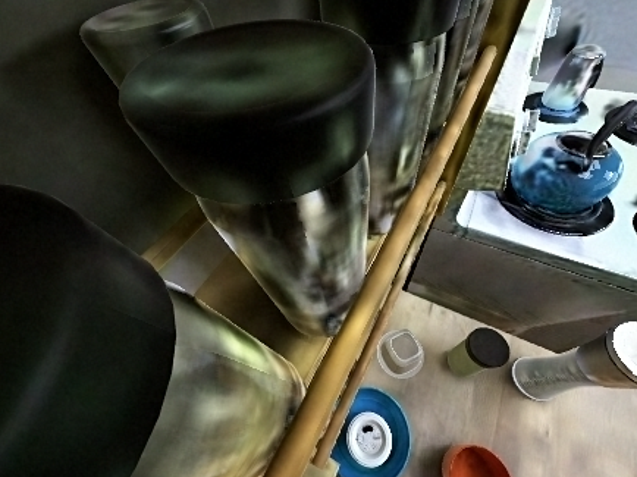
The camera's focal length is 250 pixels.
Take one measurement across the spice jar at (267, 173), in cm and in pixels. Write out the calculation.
Actual span ≈ 3.9 cm
Edge pixels: (209, 221), (375, 86)
Span in the image = sqrt((375 - 209)^2 + (221 - 86)^2) = 214 px
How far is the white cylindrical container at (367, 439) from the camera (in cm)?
27.2
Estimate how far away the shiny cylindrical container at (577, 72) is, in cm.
72.4
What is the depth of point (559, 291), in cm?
57.5
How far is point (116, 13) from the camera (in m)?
0.07
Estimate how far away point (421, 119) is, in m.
0.09
